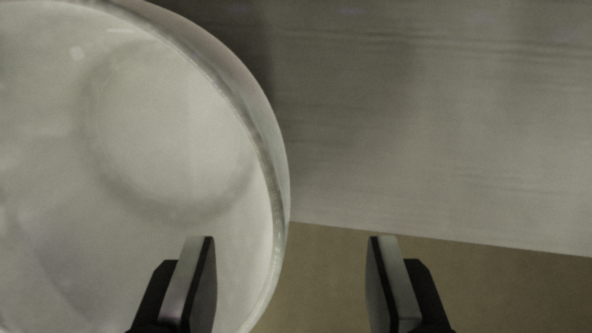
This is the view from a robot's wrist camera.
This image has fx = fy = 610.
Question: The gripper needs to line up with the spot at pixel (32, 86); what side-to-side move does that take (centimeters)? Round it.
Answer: Left 10 centimetres.

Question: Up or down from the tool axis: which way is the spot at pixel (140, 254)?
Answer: Down.

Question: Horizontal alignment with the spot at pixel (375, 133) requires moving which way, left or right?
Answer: Right.

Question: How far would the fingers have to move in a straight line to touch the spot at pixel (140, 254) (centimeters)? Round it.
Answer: About 11 centimetres.

